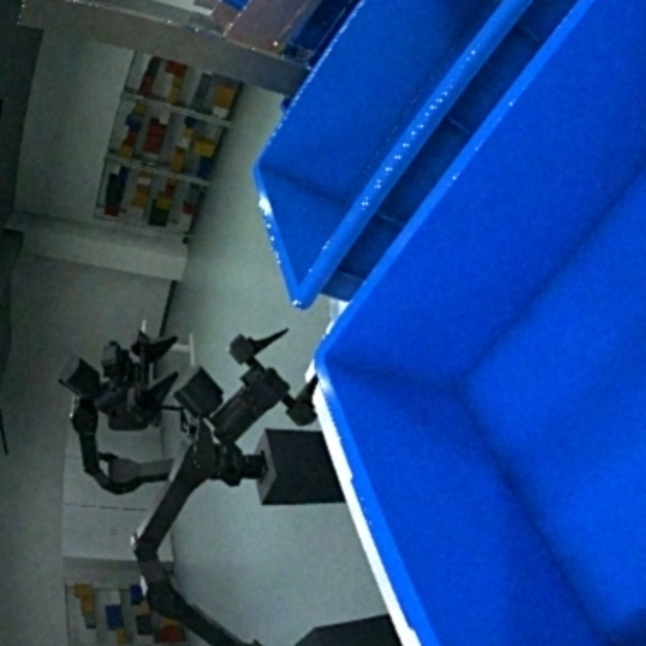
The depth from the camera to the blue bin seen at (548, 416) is 39.9 cm.
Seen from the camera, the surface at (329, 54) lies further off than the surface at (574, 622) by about 33.7 cm.
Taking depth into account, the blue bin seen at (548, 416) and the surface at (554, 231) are 16.6 cm apart.
